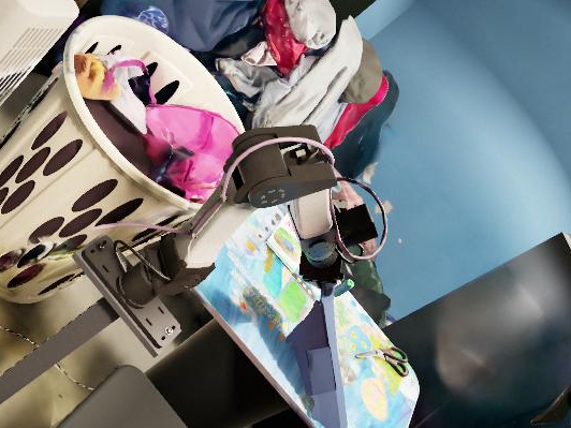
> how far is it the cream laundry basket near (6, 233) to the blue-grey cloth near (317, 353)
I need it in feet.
Looks like 2.2 feet.
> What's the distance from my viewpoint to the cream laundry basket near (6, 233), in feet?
Looks like 5.7 feet.
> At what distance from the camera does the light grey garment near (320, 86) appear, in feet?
The depth is 6.5 feet.
